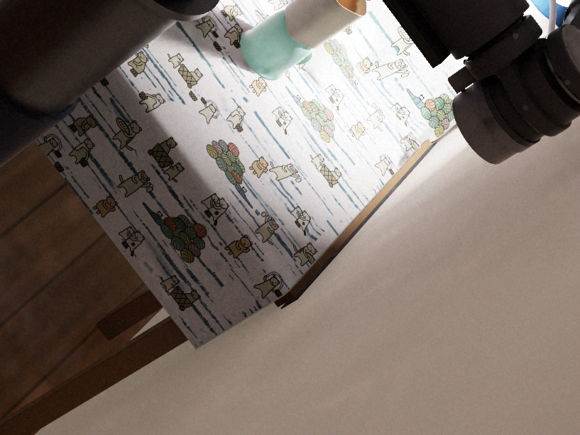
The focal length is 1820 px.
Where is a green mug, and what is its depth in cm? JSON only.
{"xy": [271, 57], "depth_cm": 270.5}
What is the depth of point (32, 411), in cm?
289.7
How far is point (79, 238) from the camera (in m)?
3.403
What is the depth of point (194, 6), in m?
2.169
